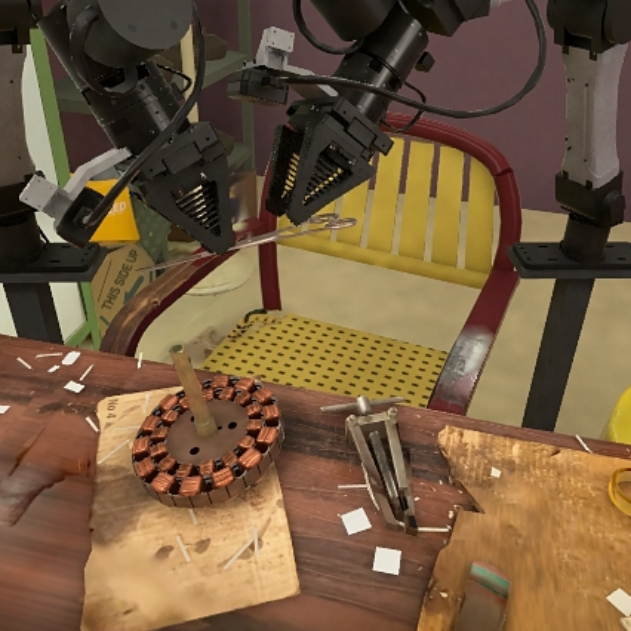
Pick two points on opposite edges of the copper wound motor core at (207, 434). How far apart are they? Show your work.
Actual span ≈ 13.7 cm
Edges: (171, 507), (236, 376)
Span in the image = sqrt((236 - 171)^2 + (507 - 376)^2) = 146 px
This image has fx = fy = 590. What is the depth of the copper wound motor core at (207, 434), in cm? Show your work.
Depth = focal length * actual span / span in the image = 590 * 13.7 / 146 = 55.4 cm
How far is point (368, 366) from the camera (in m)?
1.105
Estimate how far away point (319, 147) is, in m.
0.475
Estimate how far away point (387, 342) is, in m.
1.168
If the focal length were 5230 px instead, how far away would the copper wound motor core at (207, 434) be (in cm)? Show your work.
Depth = focal length * actual span / span in the image = 5230 * 13.7 / 146 = 490.8 cm
